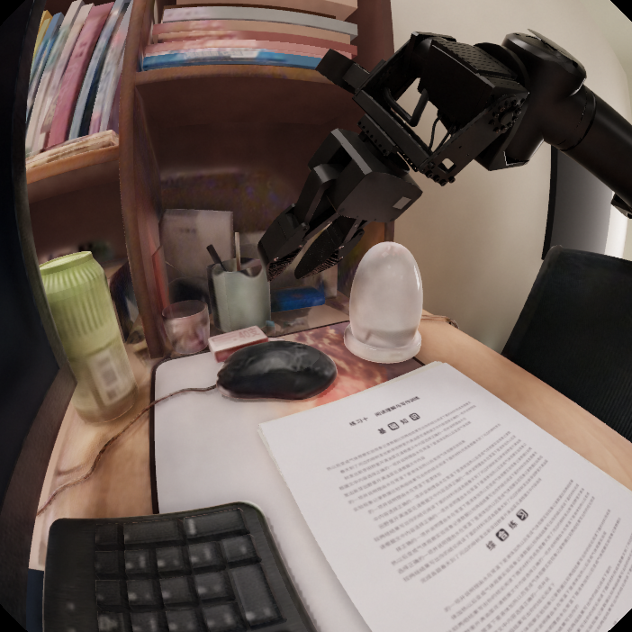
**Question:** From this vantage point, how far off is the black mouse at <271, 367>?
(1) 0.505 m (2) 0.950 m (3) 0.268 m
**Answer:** (3) 0.268 m

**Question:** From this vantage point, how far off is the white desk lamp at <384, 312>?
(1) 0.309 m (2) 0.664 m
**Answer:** (1) 0.309 m

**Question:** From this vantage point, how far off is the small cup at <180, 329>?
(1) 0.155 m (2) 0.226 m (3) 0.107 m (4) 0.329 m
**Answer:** (4) 0.329 m

